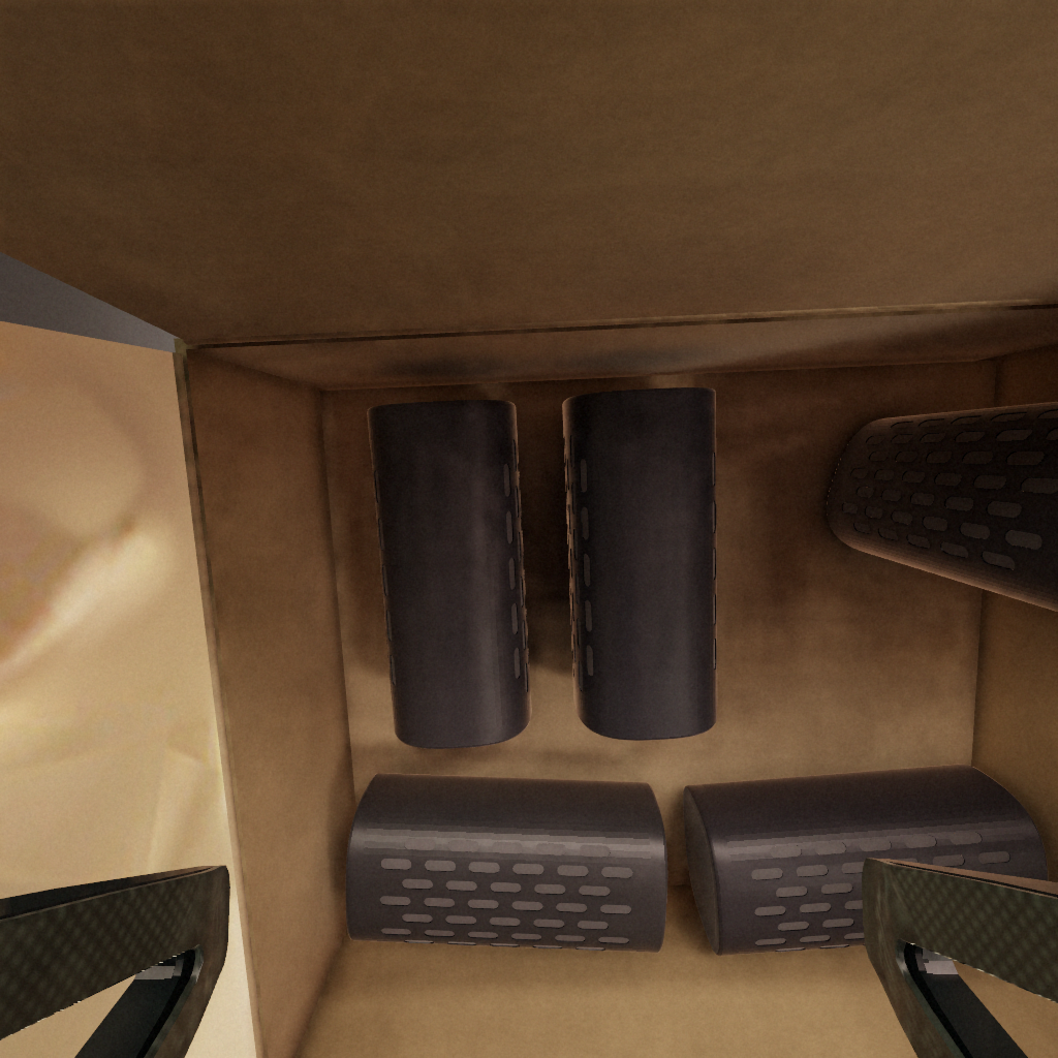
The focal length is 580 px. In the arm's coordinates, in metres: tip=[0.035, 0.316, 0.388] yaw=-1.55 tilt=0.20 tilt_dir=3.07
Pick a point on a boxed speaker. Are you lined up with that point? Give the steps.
Boxed speaker: at (471, 545)
Spot straight below the gripper: (541, 546)
Gap right in the image ≈ -0.041 m
Gap up in the image ≈ 0.017 m
Image right, in the arm's axes = (cos(yaw), sin(yaw)) = (cos(-1.55), sin(-1.55)) = (0.021, -1.000)
Image up, in the arm's axes = (-sin(yaw), cos(yaw)) = (1.000, 0.021)
Move = gap right * image right + gap up * image up = -0.041 * (0.021, -1.000) + 0.017 * (1.000, 0.021) = (0.016, 0.041) m
New position = tip + move = (0.035, 0.316) + (0.016, 0.041) = (0.051, 0.357) m
Length of the move = sqrt(0.016^2 + 0.041^2) = 0.044 m
Lined up (within 0.02 m)? 0.044 >= 0.02, so no
